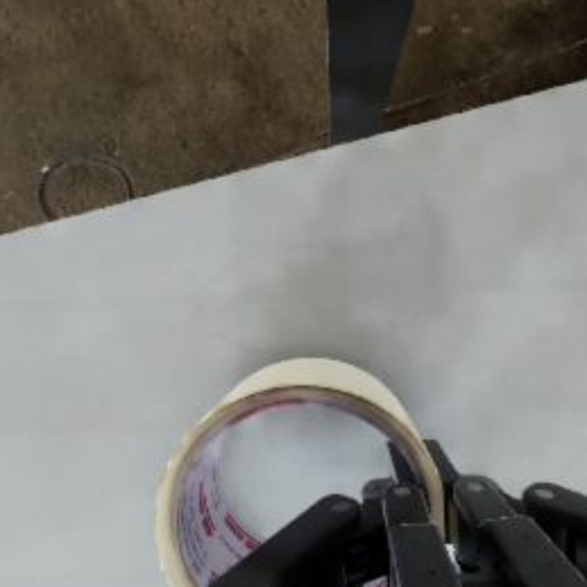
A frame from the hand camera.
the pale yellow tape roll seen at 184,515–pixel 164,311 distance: 93 mm
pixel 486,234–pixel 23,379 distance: 224 mm
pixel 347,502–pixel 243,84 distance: 1488 mm
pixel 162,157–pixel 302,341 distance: 1405 mm
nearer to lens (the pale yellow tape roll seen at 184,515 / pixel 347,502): pixel 347,502
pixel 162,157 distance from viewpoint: 1461 mm
